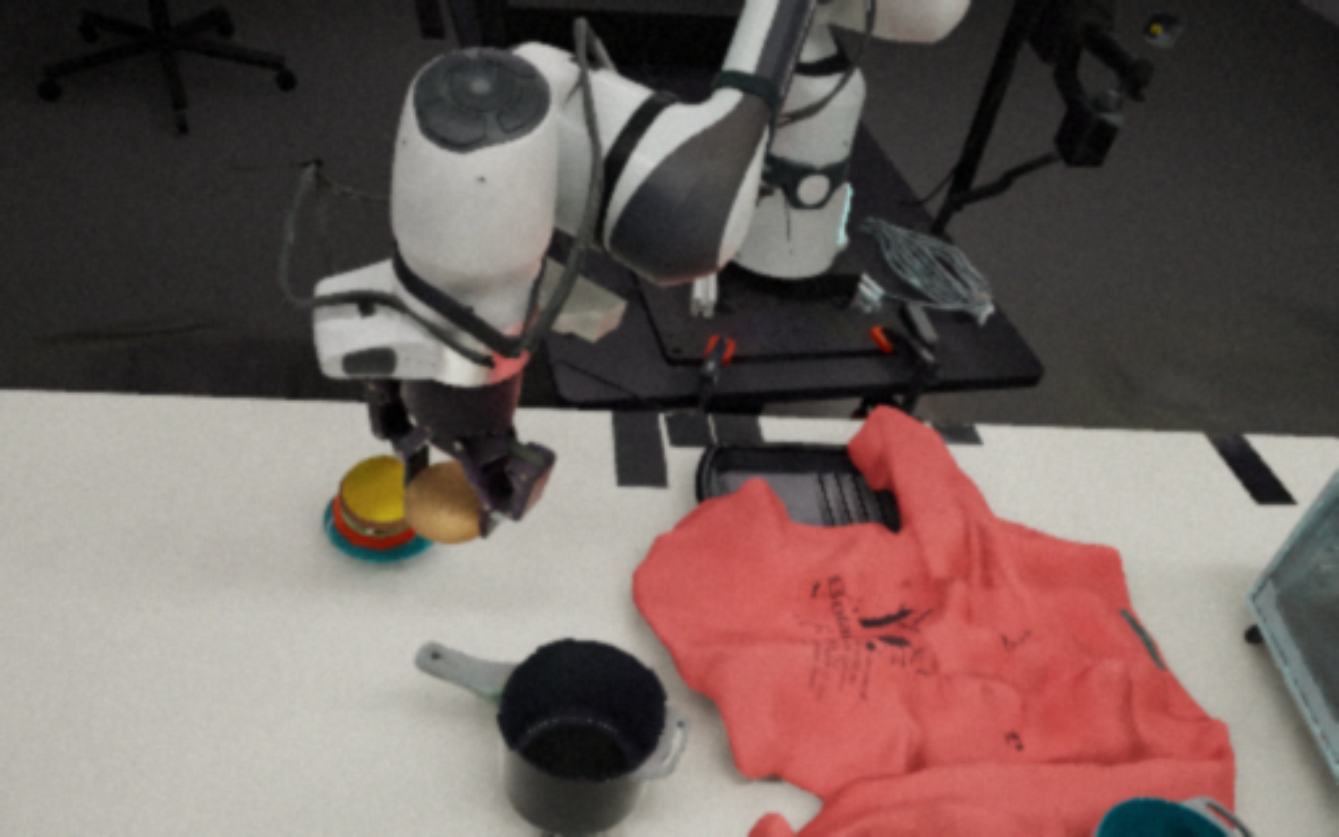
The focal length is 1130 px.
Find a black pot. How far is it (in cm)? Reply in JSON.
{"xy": [566, 738], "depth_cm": 84.5}
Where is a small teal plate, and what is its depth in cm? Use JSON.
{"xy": [336, 540], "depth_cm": 94.6}
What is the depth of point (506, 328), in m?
0.640
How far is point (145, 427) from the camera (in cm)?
102.5
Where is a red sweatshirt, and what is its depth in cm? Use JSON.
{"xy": [974, 720], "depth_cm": 88.9}
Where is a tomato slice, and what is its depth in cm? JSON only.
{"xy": [375, 542], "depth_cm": 94.2}
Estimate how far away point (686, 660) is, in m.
0.861
